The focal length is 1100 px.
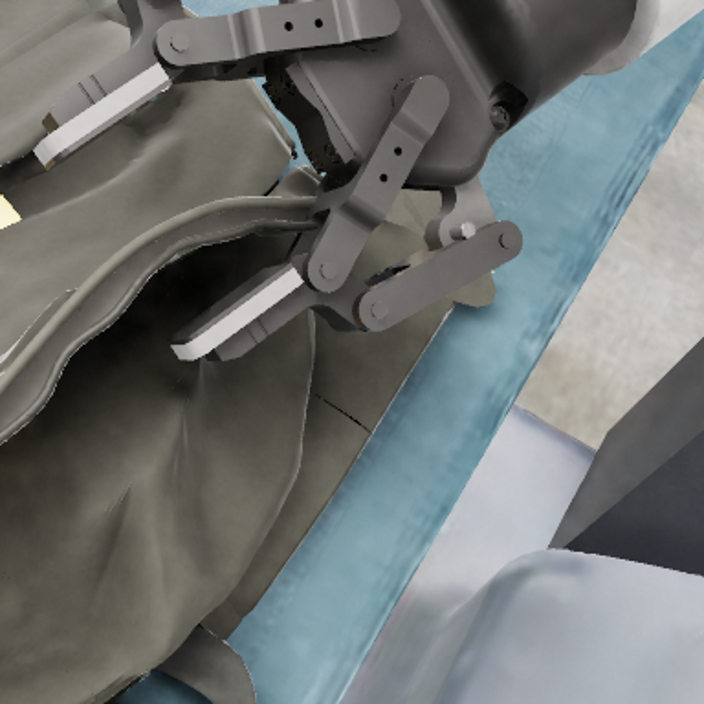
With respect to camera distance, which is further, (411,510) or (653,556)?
(653,556)

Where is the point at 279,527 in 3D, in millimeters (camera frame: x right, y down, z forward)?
(-25, 61, 384)

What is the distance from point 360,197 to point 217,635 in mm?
159

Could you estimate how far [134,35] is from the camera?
300mm

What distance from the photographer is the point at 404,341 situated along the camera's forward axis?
0.426 meters

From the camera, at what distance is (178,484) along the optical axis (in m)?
0.328

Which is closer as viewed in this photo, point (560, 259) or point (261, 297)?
point (261, 297)

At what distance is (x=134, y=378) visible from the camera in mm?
346

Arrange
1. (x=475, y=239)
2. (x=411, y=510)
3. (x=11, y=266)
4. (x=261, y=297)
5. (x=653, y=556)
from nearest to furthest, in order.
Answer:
1. (x=261, y=297)
2. (x=475, y=239)
3. (x=11, y=266)
4. (x=411, y=510)
5. (x=653, y=556)

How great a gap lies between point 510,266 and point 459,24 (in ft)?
0.528

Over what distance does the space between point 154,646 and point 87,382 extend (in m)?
0.087

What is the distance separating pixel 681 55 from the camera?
0.551m

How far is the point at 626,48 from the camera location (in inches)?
13.86

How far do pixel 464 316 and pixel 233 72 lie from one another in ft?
0.563

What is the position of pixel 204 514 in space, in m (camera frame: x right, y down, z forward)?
(-0.046, 0.050, 0.337)

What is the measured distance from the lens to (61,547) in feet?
1.041

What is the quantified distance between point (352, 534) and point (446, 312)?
0.100m

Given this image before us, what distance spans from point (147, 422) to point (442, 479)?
13.2 centimetres

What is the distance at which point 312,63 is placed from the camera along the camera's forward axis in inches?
12.10

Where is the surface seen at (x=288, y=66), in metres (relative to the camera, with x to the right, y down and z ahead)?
(-0.018, -0.079, 0.305)

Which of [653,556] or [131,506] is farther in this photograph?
[653,556]

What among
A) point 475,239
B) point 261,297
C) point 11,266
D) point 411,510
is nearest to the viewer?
point 261,297

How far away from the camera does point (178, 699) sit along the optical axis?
1.172ft
